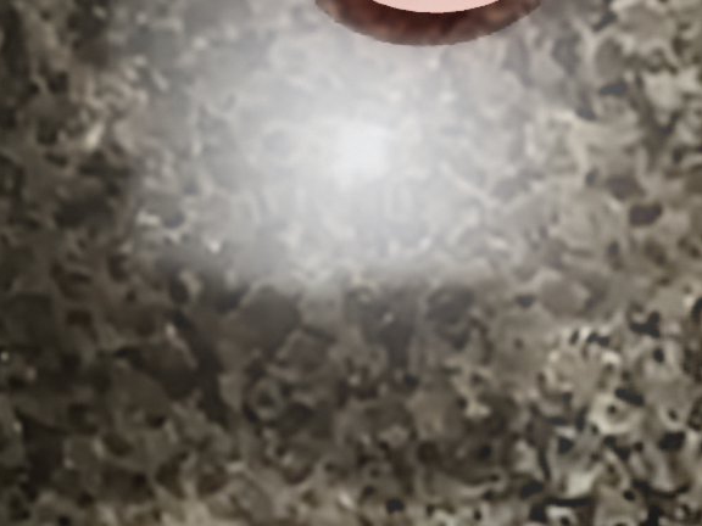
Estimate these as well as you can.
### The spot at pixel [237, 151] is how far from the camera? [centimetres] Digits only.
27.6

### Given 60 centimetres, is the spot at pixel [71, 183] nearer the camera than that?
Yes.

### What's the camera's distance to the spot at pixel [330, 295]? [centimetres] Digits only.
27.6

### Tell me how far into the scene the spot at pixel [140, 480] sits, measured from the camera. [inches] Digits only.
10.9

